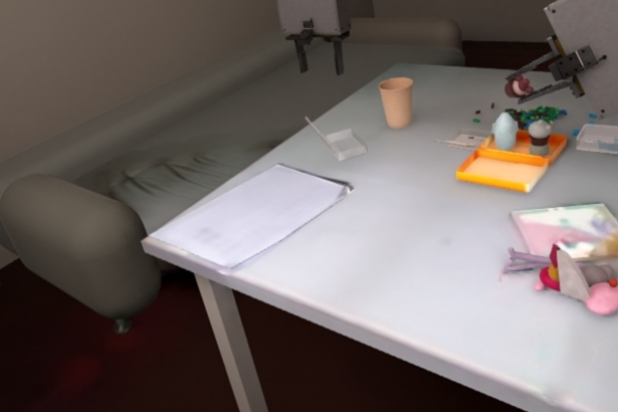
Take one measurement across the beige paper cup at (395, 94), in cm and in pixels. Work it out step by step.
True size: about 11.4 cm
Edges: (395, 77), (395, 128)
Size in pixels = 128 - 77 = 51 px
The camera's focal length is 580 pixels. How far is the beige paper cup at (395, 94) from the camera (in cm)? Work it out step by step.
Distance = focal length * true size / size in pixels = 580 * 11.4 / 51 = 129.6 cm
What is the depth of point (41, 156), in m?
2.22
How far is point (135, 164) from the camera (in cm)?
223.2
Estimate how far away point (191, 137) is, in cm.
236.3
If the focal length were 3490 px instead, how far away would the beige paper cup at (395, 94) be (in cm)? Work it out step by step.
Distance = focal length * true size / size in pixels = 3490 * 11.4 / 51 = 780.1 cm
